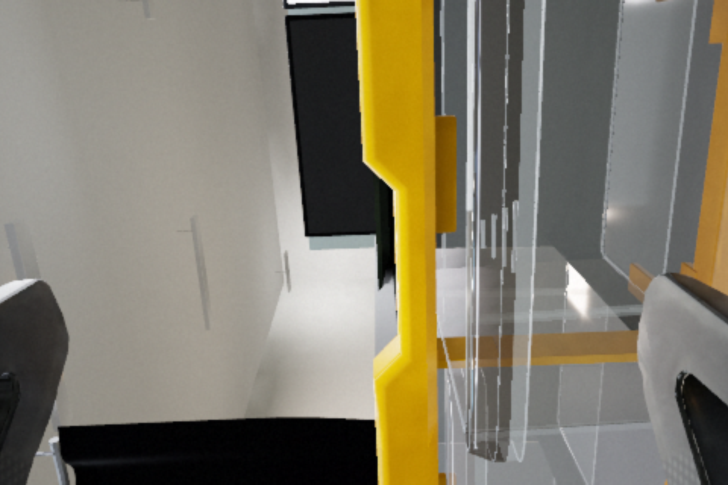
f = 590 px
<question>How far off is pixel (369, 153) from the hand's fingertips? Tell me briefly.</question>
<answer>Roughly 7.3 centimeters.</answer>
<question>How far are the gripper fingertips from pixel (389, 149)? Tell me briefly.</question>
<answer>I'd put it at 7.3 centimeters.</answer>
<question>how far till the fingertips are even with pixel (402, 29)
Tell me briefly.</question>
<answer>About 8.1 centimeters, forward only.</answer>
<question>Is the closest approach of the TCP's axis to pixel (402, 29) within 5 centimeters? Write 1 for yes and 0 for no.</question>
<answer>1</answer>
